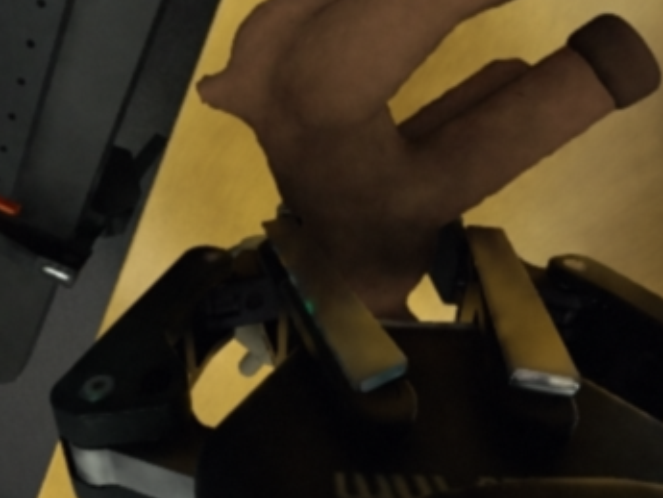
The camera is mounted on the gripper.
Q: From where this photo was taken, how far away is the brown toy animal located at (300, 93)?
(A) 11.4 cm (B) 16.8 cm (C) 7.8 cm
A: A
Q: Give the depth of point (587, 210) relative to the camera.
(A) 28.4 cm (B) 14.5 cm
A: A
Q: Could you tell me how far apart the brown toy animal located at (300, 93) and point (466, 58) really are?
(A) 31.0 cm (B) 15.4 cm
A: B
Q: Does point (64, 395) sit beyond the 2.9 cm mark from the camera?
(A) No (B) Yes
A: B
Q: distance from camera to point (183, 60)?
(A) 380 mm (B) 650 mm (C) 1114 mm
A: C
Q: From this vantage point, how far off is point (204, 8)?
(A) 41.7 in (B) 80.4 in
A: A
